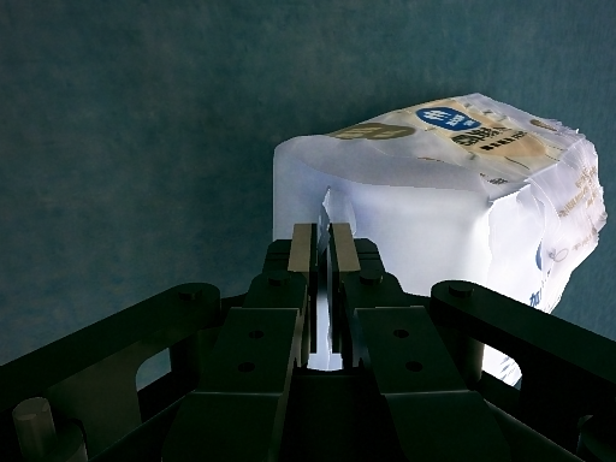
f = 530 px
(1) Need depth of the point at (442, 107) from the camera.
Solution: 28.4 cm
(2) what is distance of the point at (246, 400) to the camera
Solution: 6.7 cm
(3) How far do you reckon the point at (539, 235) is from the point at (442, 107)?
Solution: 12.9 cm
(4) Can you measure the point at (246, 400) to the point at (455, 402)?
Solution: 2.6 cm
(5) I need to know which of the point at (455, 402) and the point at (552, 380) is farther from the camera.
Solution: the point at (552, 380)
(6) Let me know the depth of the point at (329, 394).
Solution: 8.1 cm
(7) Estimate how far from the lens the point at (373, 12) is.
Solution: 30.5 cm
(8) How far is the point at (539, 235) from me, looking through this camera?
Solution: 17.4 cm
